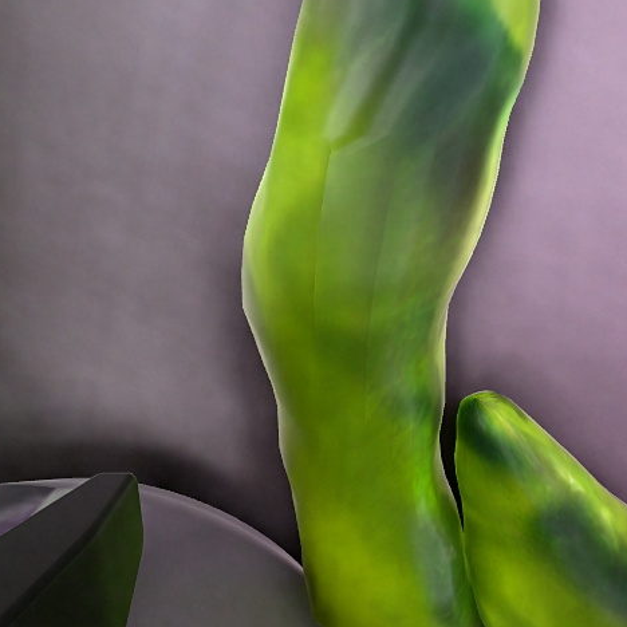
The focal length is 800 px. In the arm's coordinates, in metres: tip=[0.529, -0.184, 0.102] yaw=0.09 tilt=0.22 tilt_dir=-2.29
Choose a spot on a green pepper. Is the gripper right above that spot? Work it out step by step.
Green pepper: pixel (449, 77)
Spot straight below the gripper: (424, 310)
Offset right in the image ≈ 0.001 m
Offset up in the image ≈ 0.037 m
Image right, in the arm's axes = (cos(yaw), sin(yaw)) = (cos(0.09), sin(0.09)) = (0.996, 0.090)
Image up, in the arm's axes = (-sin(yaw), cos(yaw)) = (-0.090, 0.996)
Move = offset right × image right + offset up × image up = 0.001 × (0.996, 0.090) + 0.037 × (-0.090, 0.996) = (-0.002, 0.037) m
Goal = tip + move = (0.529, -0.184) + (-0.002, 0.037) = (0.527, -0.147) m
Length of the move = √((-0.002)² + 0.037²) = 0.037 m
Lined up (within 0.02 m)? 0.037 ≥ 0.02, so no
